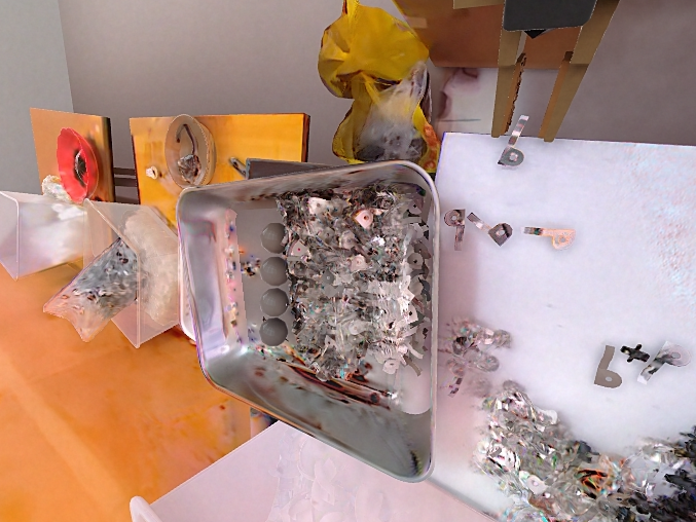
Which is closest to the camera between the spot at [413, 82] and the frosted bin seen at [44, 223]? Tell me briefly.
Pretty sure it's the spot at [413, 82].

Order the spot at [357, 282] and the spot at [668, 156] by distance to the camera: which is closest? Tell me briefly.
The spot at [668, 156] is closer.

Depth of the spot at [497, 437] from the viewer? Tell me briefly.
Somewhere near 0.197 meters.

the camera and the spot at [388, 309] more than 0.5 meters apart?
no

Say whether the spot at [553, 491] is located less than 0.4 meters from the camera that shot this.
yes

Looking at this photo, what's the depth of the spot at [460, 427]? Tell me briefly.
Estimated at 0.212 meters.

